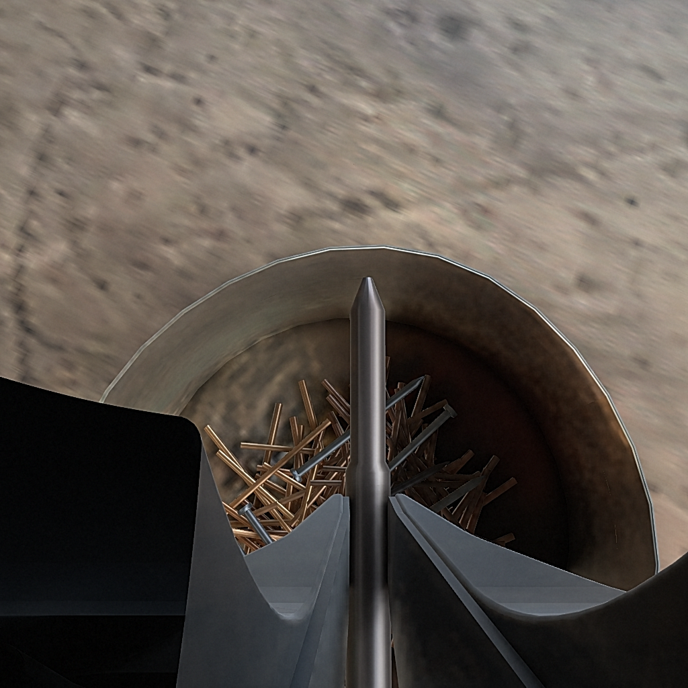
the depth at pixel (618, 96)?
About 20.6 centimetres from the camera.

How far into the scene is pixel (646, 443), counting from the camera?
Pixel (646, 443) sits about 18.5 centimetres away.

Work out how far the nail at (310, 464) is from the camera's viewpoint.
Maybe 17.5 centimetres.

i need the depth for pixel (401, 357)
Around 19.0 centimetres.

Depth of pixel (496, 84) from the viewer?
About 20.7 centimetres from the camera.

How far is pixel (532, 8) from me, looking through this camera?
It's roughly 21.2 centimetres from the lens.

